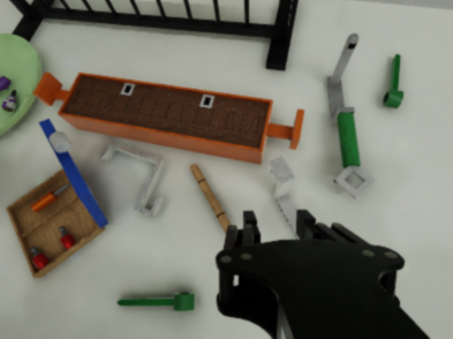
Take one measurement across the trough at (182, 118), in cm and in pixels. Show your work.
Actual size ≈ 32.5 cm
Edges: (35, 96), (299, 137)
Apparent size = √((299 - 35)² + (137 - 96)²) = 267 px
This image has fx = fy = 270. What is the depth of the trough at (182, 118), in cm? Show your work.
Distance = focal length · actual size / apparent size = 270 · 32.5 / 267 = 32.9 cm
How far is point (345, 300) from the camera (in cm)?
10.3
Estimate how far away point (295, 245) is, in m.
0.14
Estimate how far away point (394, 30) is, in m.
0.37
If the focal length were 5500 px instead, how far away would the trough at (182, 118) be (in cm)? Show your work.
Distance = focal length · actual size / apparent size = 5500 · 32.5 / 267 = 669.5 cm
